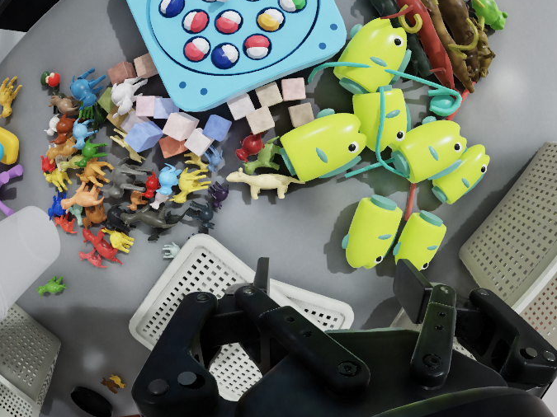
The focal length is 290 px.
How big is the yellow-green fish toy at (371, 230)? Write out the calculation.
True size ≈ 7.8 cm
Opposite edges: (356, 267), (386, 198)
Size in the image = sqrt((386 - 356)^2 + (267 - 198)^2) = 75 px
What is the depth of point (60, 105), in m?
0.20
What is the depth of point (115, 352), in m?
0.39
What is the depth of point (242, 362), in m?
0.34
